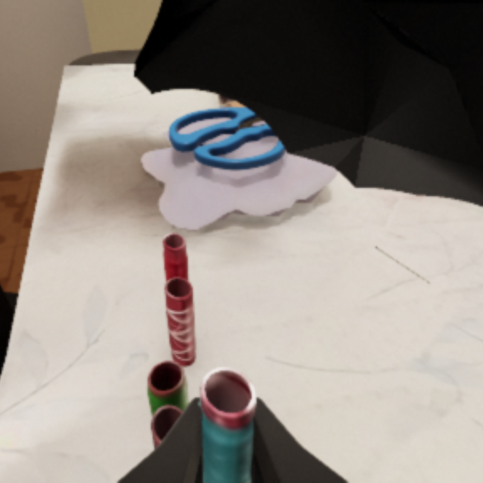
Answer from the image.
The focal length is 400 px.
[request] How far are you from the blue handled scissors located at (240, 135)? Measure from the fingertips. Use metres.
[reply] 0.263 meters
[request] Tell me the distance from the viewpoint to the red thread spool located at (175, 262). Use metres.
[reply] 0.224 meters
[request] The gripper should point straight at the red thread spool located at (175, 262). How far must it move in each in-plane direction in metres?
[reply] left by 0.026 meters / up by 0.007 meters
